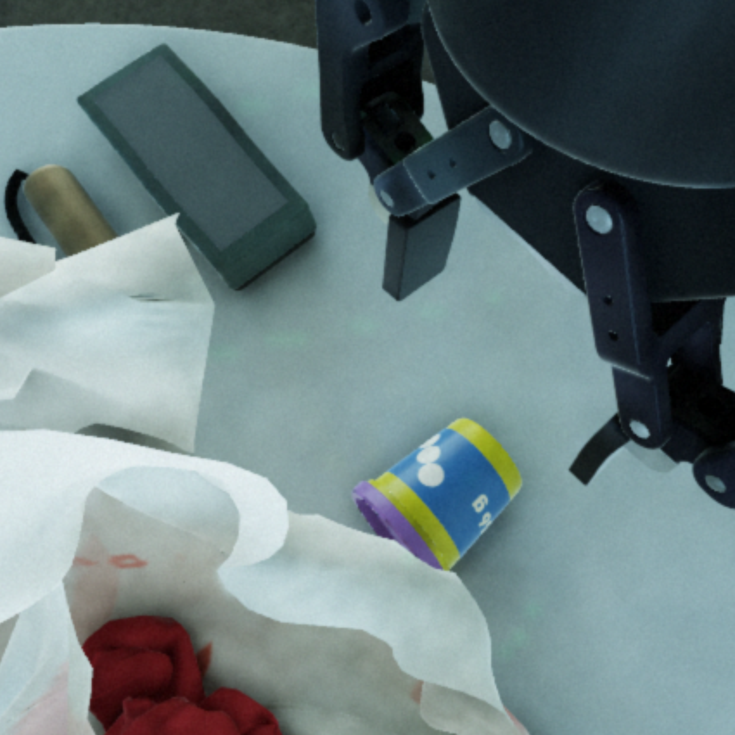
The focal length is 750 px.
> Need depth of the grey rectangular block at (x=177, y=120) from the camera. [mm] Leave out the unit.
359
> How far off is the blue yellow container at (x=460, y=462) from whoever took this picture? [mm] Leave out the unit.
283
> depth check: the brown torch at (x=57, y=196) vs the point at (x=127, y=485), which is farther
brown torch at (x=57, y=196)
